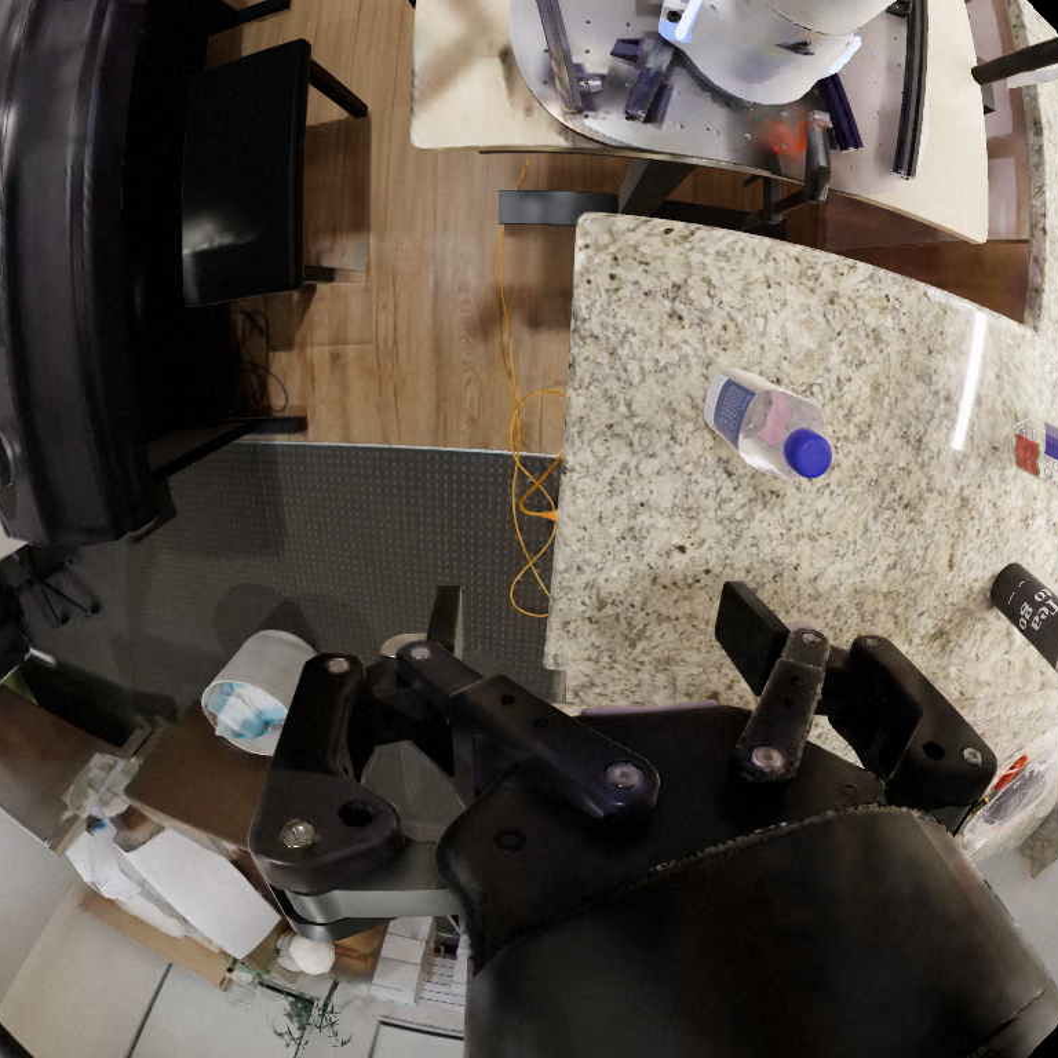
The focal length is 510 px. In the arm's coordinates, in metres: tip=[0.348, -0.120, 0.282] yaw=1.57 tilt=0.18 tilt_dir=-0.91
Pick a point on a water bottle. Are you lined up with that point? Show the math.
Water bottle: at (750, 415)
Spot straight below the gripper: (578, 405)
Offset right in the image ≈ 0.121 m
Offset up in the image ≈ 0.029 m
Image right, in the arm's axes = (cos(yaw), sin(yaw)) = (cos(1.57), sin(1.57)) = (0.001, 1.000)
Image up, in the arm's axes = (-sin(yaw), cos(yaw)) = (-1.000, 0.001)
Move = offset right × image right + offset up × image up = 0.121 × (0.001, 1.000) + 0.029 × (-1.000, 0.001) = (-0.029, 0.121) m
Goal = tip + move = (0.348, -0.120) + (-0.029, 0.121) = (0.319, 0.001) m
Length of the move = √((-0.029)² + 0.121²) = 0.124 m
Lined up (within 0.02 m)? 0.124 ≥ 0.02, so no
